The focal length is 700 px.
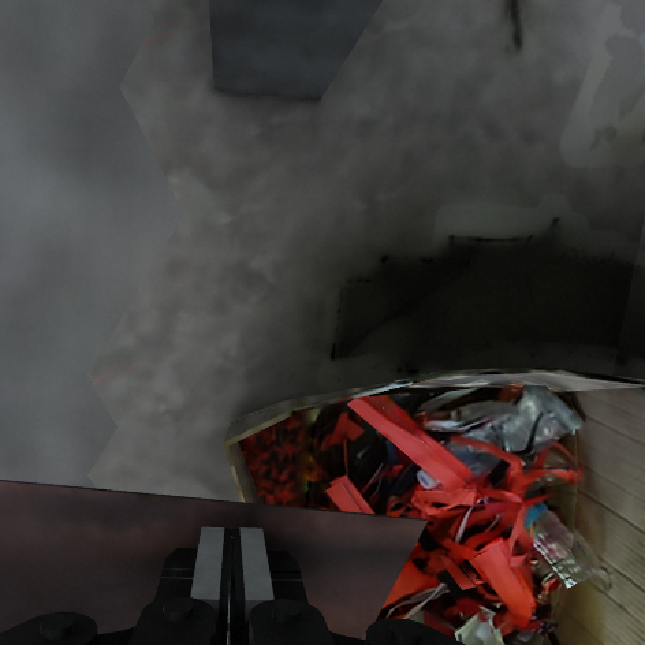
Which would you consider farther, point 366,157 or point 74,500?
point 366,157

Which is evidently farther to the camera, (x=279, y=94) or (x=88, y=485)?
(x=88, y=485)

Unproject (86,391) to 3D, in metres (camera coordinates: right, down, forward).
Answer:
(-0.344, 0.100, 0.989)

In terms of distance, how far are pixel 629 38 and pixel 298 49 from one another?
0.502 metres

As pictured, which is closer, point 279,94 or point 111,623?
point 111,623

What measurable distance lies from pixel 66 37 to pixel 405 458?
70.8 cm

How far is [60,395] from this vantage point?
3.233ft

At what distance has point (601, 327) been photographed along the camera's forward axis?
3.524 ft

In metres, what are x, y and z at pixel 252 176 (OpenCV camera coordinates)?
(-0.098, -0.194, 0.971)

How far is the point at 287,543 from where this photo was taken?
154mm

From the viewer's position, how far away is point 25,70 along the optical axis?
91.0 centimetres

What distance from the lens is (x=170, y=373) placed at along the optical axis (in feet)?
3.284

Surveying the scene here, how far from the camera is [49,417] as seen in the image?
0.989 metres

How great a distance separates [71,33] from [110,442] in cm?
55.3

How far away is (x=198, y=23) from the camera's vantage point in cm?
93.1

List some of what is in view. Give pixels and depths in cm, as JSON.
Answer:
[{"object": "long red strip scrap", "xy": [362, 409], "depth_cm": 89.0}, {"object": "crumpled translucent wrapper", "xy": [541, 422], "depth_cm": 98.2}]

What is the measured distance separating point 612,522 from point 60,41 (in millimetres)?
961

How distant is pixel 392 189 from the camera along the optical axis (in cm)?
99.9
